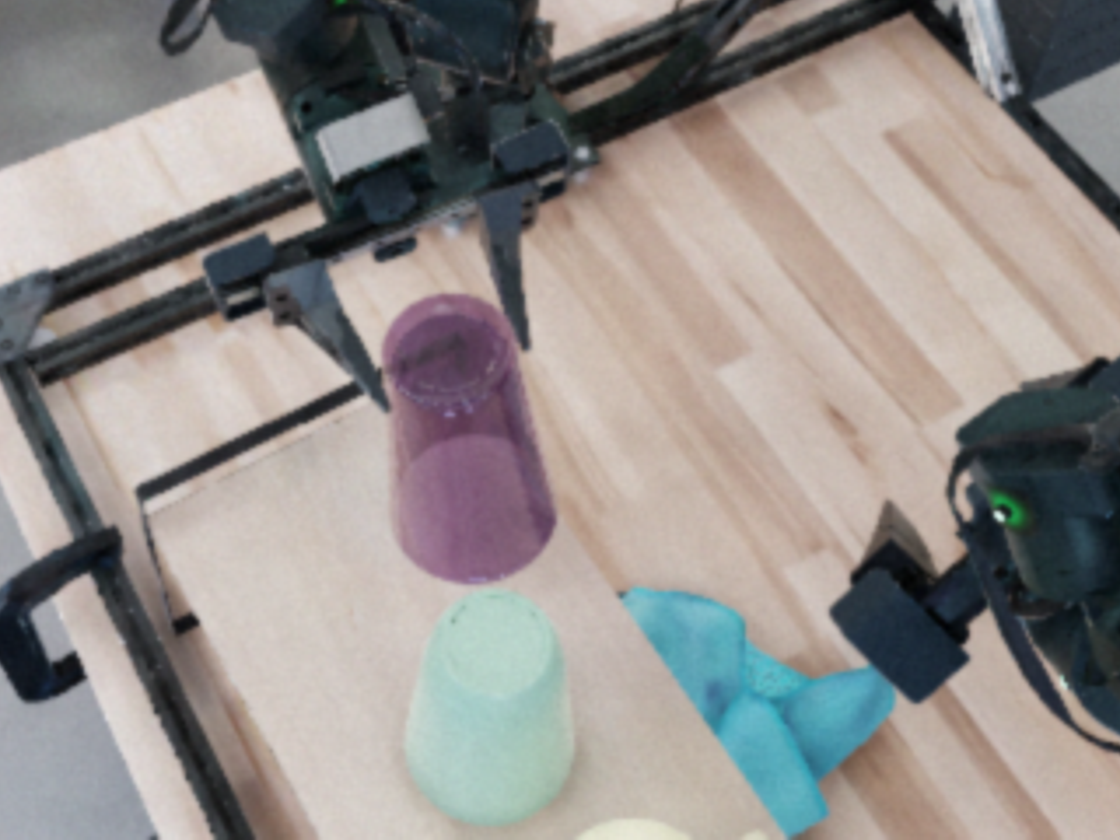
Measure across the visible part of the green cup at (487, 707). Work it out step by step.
True size ≈ 7.6 cm
Endpoints: (410, 707), (570, 707)
Size in pixels = 570 - 410 = 160 px
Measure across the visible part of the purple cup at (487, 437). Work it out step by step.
True size ≈ 7.5 cm
Endpoints: (389, 442), (541, 435)
Size in pixels = sqrt((541 - 389)^2 + (442 - 435)^2) = 152 px
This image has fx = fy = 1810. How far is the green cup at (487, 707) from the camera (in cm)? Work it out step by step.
Distance = focal length * true size / size in pixels = 1810 * 7.6 / 160 = 86.0 cm
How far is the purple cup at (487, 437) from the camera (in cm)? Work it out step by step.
Distance = focal length * true size / size in pixels = 1810 * 7.5 / 152 = 89.3 cm
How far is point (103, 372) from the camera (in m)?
1.212
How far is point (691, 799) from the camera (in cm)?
89.1
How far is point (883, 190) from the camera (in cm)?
129.4
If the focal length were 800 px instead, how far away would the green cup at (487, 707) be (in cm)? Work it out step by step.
Distance = focal length * true size / size in pixels = 800 * 7.6 / 160 = 38.0 cm
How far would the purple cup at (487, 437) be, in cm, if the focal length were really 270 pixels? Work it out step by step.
Distance = focal length * true size / size in pixels = 270 * 7.5 / 152 = 13.3 cm
